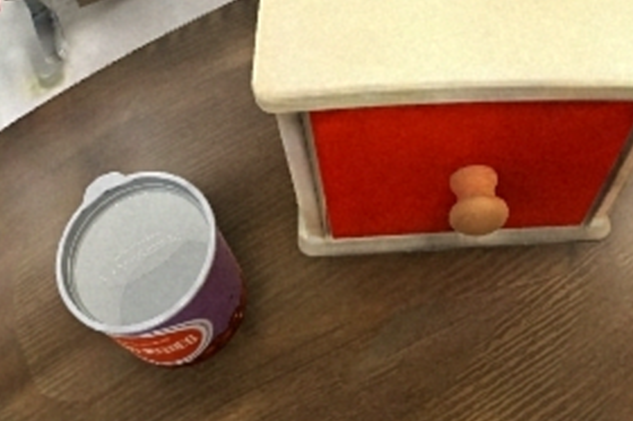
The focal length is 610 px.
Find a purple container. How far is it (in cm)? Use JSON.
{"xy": [188, 349], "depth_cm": 23.3}
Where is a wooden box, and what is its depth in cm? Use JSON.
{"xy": [561, 69], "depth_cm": 17.4}
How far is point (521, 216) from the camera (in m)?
0.256
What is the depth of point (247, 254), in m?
0.271
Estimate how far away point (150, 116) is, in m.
0.308
